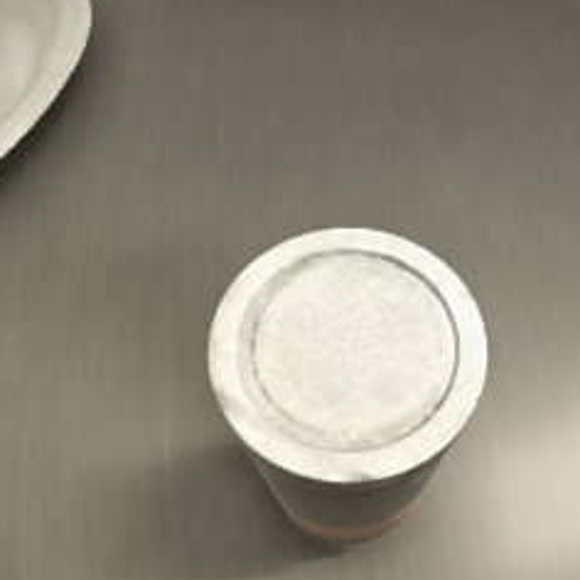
closer: the spot at [215, 509] or the white plate at [13, 82] = spot at [215, 509]
true distance the white plate at [13, 82] to the spot at [33, 480] (meters) = 0.204
the spot at [372, 35] distance to camera (meters) = 0.262
the spot at [82, 74] z distance from camera (meters) = 0.267
the spot at [224, 286] or the spot at [94, 532] in front = spot at [94, 532]
measured depth of the spot at [283, 45] (meters) = 0.262
the spot at [33, 480] depth from viewpoint (meters) = 0.167
